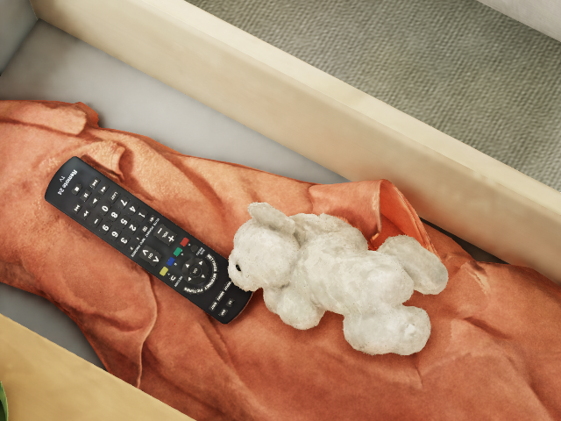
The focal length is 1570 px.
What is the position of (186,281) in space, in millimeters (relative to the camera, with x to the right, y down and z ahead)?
(-84, 64, 1405)

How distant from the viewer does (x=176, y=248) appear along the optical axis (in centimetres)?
141.0

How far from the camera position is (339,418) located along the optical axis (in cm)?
137.5

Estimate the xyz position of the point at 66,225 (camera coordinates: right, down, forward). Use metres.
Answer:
(-0.196, 0.014, 1.437)

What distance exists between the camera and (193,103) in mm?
1493

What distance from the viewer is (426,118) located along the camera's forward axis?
79.67 inches

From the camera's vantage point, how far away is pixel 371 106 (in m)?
1.30

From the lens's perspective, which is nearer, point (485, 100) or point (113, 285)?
point (113, 285)

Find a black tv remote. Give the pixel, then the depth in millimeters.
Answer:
(209, 285), 1401 millimeters

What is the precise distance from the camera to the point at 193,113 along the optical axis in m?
1.49

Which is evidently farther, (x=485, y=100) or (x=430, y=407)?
(x=485, y=100)

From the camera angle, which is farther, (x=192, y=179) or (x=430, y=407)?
(x=192, y=179)

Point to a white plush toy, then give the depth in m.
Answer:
[295,278], 1.353 m

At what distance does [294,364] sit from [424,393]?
117 mm

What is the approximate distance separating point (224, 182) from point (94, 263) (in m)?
0.14

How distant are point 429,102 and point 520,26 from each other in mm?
161

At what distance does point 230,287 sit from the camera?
1400mm

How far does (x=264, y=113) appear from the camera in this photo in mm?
1426

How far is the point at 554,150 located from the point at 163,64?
0.72 m
